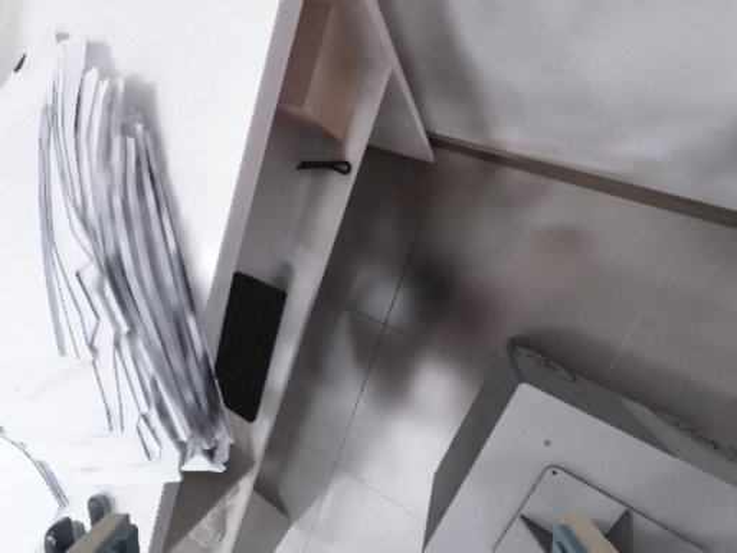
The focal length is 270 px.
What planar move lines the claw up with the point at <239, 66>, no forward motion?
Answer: left by 9.5 cm, then up by 20.1 cm
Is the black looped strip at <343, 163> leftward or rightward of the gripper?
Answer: left
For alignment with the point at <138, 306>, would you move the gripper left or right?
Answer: left
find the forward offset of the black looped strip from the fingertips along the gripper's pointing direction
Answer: 36.9 cm
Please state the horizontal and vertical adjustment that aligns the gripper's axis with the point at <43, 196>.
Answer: left by 25.0 cm, then up by 10.3 cm
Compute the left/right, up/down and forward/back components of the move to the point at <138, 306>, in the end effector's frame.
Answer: left by 17.5 cm, then up by 1.7 cm, then forward by 15.0 cm
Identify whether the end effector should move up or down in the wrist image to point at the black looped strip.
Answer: up
